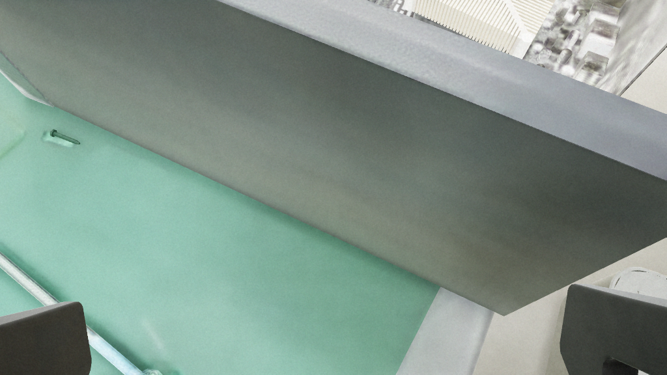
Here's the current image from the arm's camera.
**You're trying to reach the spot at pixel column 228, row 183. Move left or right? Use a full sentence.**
Horizontally, the spot at pixel column 228, row 183 is offset from the gripper to the left.

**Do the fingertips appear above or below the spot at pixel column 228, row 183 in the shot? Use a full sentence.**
In the shot, the fingertips are below the spot at pixel column 228, row 183.

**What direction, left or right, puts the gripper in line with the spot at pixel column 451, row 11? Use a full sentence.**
In this image, the spot at pixel column 451, row 11 sits on the gripper's right.

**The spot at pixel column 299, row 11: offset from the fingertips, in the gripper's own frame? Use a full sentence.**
The fingertips will meet the spot at pixel column 299, row 11 after a gripper-frame move of 0.8 cm to the left, 5.6 cm up and 7.1 cm forward.

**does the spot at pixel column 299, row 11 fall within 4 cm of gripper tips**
No.

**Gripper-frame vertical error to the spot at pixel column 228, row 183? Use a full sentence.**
The up/down move of the end effector in its own frame that lines it up with the spot at pixel column 228, row 183 is 3.9 cm down.

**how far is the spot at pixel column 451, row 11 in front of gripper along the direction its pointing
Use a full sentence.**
The along-axis distance from the fingertips to the spot at pixel column 451, row 11 works out to 23.2 cm.

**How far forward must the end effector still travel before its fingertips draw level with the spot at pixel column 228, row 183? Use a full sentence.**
The spot at pixel column 228, row 183 lies ahead of the gripper tips, along the gripper axis, by 21.3 cm.

